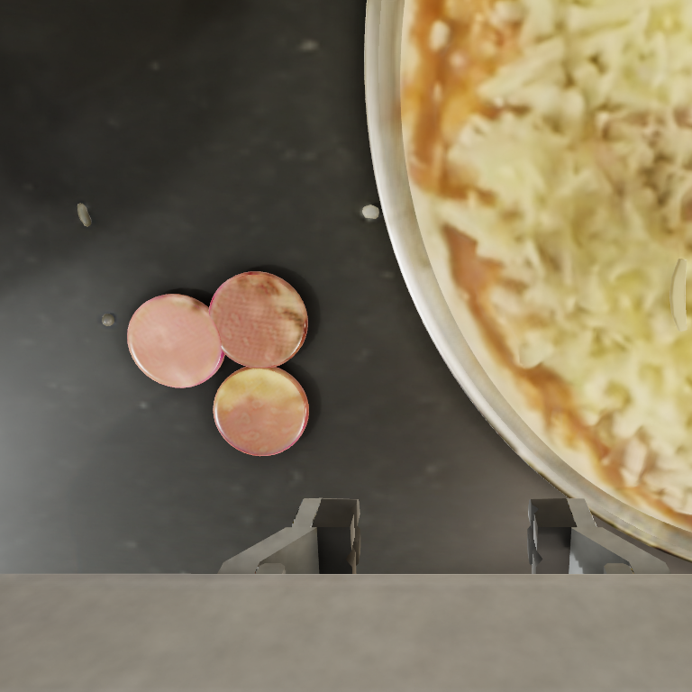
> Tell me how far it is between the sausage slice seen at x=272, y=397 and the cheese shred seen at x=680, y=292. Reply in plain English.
Straight-line distance, the sausage slice seen at x=272, y=397 to the cheese shred seen at x=680, y=292: 143 mm.
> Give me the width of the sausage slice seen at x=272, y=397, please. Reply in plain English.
Edge to edge, the sausage slice seen at x=272, y=397 spans 35 mm.
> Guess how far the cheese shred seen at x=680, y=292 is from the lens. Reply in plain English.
Relative to the camera, the cheese shred seen at x=680, y=292 sits at a depth of 209 mm.
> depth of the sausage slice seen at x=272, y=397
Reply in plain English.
The distance between the lens and the sausage slice seen at x=272, y=397 is 240 mm.
